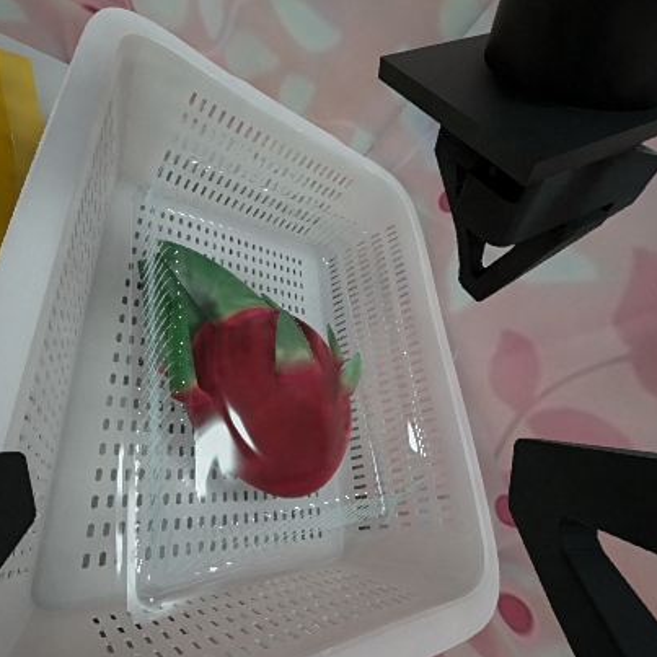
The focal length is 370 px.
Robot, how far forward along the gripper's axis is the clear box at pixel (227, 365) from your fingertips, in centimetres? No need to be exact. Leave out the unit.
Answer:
9
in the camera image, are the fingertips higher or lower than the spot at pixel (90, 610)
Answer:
higher
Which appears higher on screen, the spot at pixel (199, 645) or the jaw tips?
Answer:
the jaw tips
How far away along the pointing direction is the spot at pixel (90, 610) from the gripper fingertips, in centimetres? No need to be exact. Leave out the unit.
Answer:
8
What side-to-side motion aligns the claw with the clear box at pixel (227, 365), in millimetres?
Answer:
33 to the left
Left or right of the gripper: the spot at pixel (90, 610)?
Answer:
left
